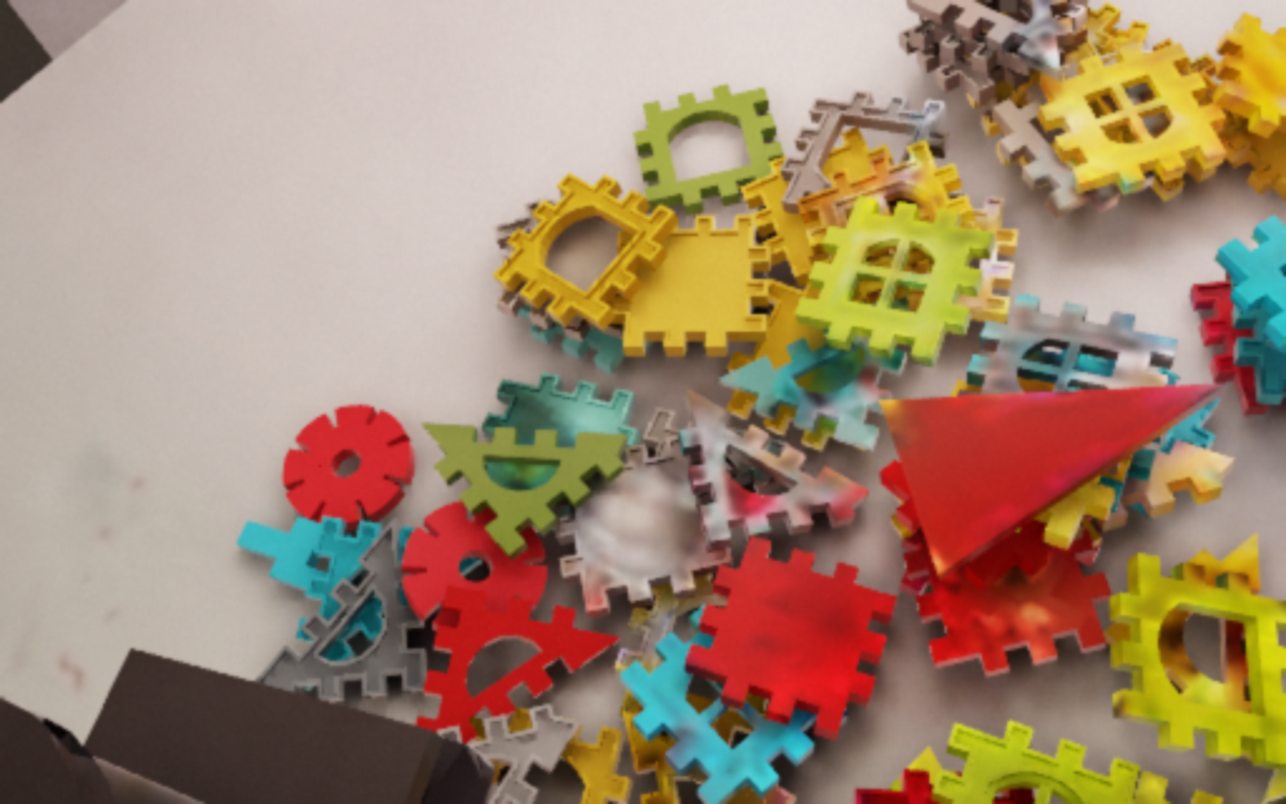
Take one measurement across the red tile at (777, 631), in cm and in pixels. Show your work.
Real span ≈ 5.1 cm
Edge pixels: (704, 608), (878, 664)
Span in pixels = sqrt((878 - 704)^2 + (664 - 608)^2) = 183 px
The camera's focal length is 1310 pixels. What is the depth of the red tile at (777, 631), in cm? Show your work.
Depth = focal length * real span / span in pixels = 1310 * 5.1 / 183 = 36.5 cm
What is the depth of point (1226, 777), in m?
0.35
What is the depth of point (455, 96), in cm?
51.6
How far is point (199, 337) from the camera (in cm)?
47.8
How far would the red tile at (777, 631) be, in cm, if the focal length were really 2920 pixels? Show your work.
Depth = focal length * real span / span in pixels = 2920 * 5.1 / 183 = 81.4 cm
